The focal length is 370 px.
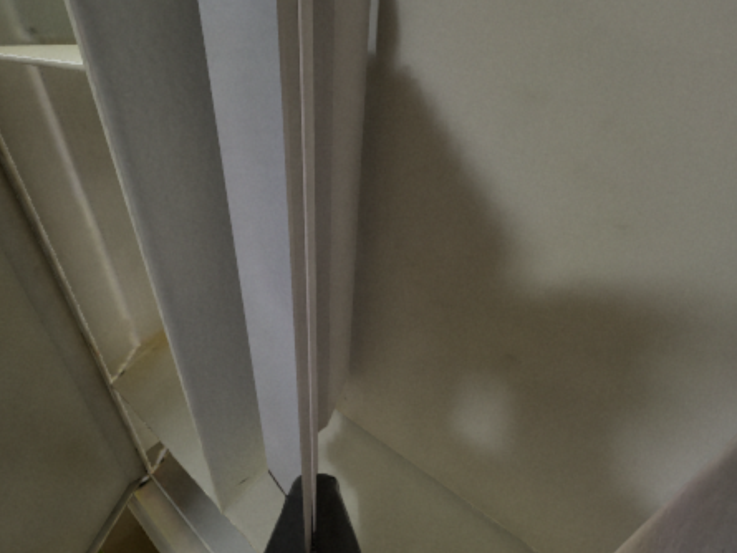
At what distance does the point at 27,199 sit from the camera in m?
0.168

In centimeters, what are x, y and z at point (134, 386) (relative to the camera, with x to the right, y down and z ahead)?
(-16.5, 7.8, 24.2)

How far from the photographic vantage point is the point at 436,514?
19.8 cm

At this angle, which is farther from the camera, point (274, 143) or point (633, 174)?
point (633, 174)

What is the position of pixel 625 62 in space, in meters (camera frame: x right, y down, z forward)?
(0.061, -0.052, 0.100)

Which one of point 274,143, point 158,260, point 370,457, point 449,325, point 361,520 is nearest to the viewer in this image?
point 274,143

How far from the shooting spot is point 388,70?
0.132 metres

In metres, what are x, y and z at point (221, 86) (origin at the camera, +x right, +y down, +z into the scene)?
(-0.030, -0.039, 0.073)

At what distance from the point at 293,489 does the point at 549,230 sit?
10.5cm

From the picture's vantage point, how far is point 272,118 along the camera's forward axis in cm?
6.4

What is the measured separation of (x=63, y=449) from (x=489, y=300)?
0.284 metres

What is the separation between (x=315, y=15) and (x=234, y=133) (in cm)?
3.7

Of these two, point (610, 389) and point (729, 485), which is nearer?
point (729, 485)

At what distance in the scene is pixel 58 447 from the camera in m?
0.221

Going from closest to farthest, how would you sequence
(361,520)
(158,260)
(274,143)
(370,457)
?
(274,143) < (158,260) < (361,520) < (370,457)

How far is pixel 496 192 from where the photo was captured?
129 mm

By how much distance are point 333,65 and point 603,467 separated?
16.7 centimetres

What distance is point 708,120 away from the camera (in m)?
0.097

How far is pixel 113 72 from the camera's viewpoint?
3.09 inches

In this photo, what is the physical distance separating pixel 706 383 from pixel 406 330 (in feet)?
0.322

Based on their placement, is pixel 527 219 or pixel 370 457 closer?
pixel 527 219

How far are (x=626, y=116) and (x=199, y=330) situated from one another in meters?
0.140

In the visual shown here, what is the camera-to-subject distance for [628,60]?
99 millimetres
